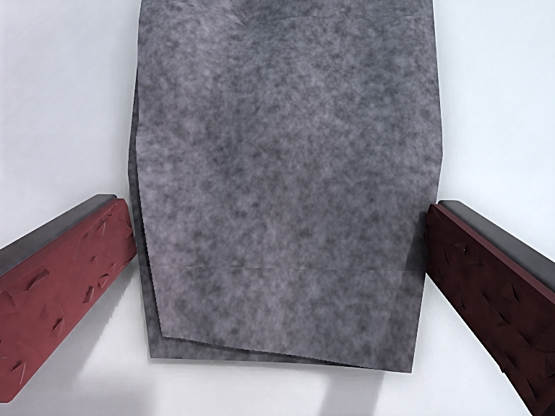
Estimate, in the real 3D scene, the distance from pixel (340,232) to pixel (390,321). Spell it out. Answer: Two centimetres.
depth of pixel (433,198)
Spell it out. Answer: Seven centimetres.
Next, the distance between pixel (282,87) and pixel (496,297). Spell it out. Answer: Seven centimetres.
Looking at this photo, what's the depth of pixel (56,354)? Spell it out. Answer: Eight centimetres.
